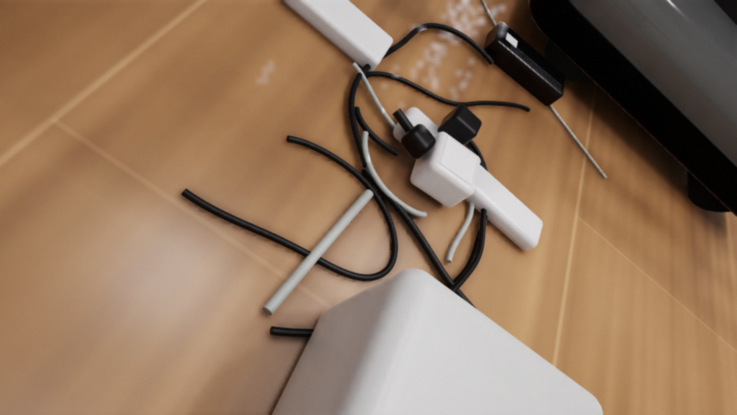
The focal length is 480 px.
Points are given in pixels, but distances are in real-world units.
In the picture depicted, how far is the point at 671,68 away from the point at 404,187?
54.1 centimetres

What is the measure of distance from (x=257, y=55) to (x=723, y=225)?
3.413ft

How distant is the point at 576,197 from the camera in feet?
2.595

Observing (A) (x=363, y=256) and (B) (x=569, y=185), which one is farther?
(B) (x=569, y=185)

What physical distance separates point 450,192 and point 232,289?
0.279 m

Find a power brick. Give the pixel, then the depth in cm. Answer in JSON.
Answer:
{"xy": [514, 52], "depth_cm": 79.3}

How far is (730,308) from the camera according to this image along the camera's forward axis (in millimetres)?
911

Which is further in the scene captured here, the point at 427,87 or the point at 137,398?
the point at 427,87

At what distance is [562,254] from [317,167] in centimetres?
39.9

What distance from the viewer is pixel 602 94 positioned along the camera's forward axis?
38.92 inches

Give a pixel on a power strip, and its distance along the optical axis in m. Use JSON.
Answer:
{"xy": [499, 198], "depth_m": 0.640}

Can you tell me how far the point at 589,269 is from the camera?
0.732 meters

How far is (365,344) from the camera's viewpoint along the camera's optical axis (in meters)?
0.327

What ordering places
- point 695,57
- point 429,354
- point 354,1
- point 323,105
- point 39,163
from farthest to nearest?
point 695,57 > point 354,1 > point 323,105 > point 39,163 > point 429,354

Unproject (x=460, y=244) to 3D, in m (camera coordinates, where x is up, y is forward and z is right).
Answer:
(-0.047, 0.610, 0.116)

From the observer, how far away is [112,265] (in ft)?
1.297

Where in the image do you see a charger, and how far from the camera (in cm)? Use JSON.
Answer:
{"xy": [458, 177], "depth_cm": 56.6}

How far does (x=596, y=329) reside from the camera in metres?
0.683

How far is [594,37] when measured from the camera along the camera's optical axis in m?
0.807

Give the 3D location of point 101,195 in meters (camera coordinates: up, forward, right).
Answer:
(0.010, 0.412, -0.228)
